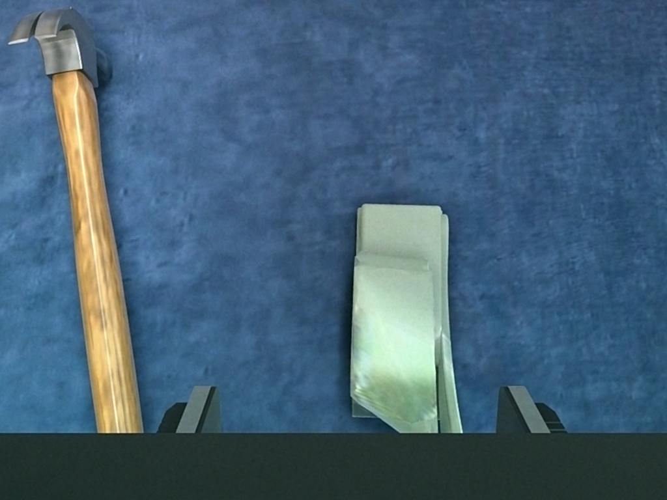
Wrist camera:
1. Please report the distance between the lens and the hammer at x=113, y=368. Give it in cm. Answer in JSON.
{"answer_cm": 32.2}
2. What's the depth to point x=172, y=394? Give it in cm. Answer in JSON.
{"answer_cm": 35.6}
3. Under 50 cm from the camera, point x=307, y=228? Answer in JSON.
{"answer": true}
4. I want to know how far point x=542, y=33 is from the hammer at x=113, y=368. Give it in cm. Answer in JSON.
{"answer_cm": 30.3}
5. How far is point x=604, y=220 from me, looking through this camera? Give it in cm. Answer in JSON.
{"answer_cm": 37.7}
